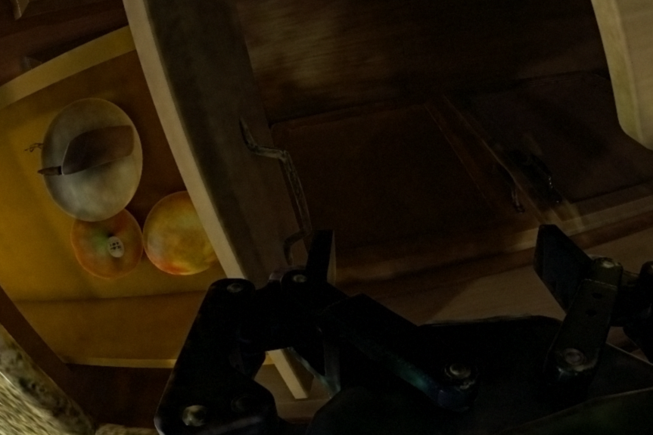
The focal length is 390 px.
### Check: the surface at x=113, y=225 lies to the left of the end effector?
yep

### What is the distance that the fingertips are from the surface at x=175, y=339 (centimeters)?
26.4 cm

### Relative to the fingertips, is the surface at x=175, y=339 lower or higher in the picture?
lower

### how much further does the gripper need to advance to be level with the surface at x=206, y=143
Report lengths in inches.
0.8 in

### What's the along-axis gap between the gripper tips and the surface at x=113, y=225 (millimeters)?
87 mm

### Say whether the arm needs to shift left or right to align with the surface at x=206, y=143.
left

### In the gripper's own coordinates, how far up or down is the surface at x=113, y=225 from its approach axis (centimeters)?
down: 4.0 cm

